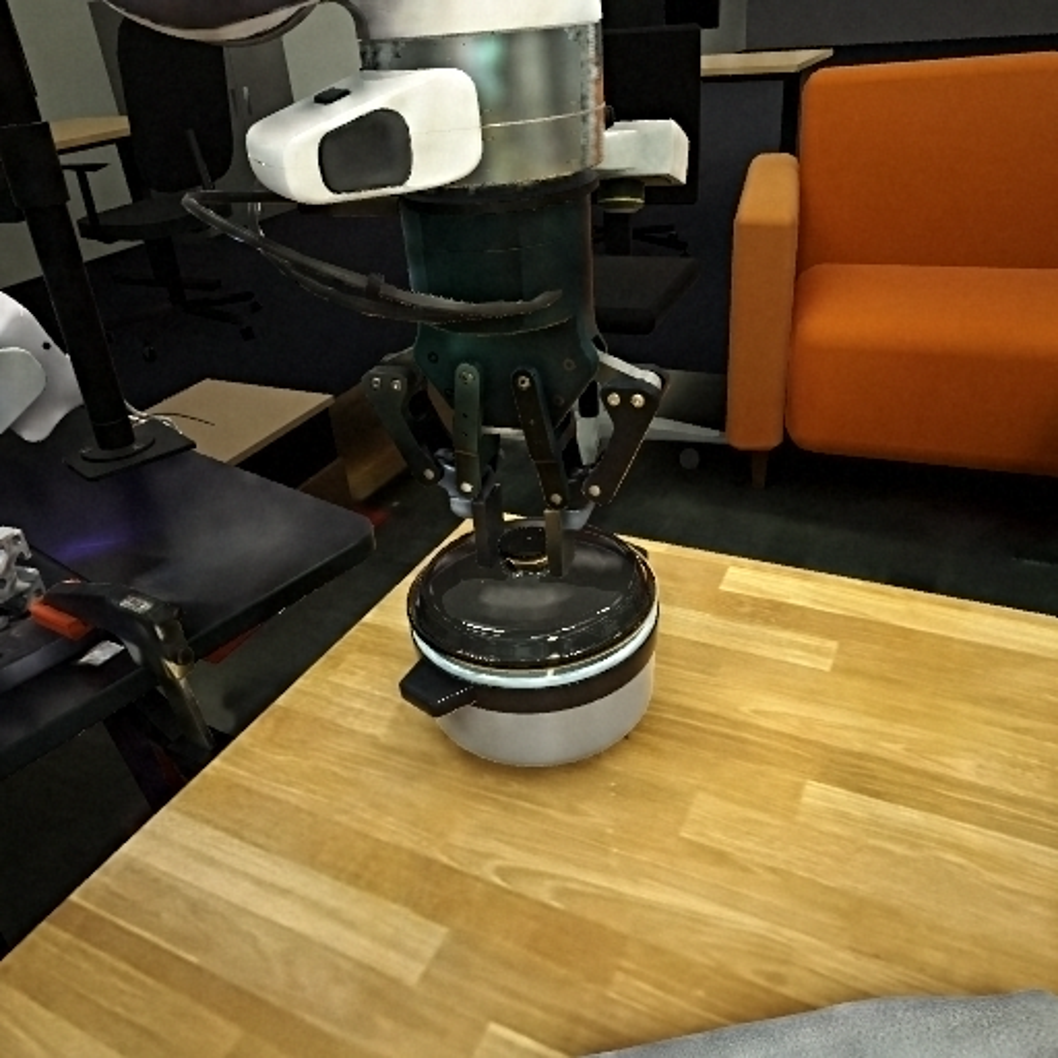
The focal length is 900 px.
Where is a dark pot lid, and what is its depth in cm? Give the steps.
Pixel: (598, 600)
Opposite edges: (407, 594), (659, 594)
Apparent size = 659 - 407 = 252 px
Real size ≈ 12.5 cm
Depth = focal length * real size / apparent size = 900 * 12.5 / 252 = 44.6 cm
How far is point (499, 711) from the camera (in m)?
0.41
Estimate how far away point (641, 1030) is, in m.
0.33
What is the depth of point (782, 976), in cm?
34.0
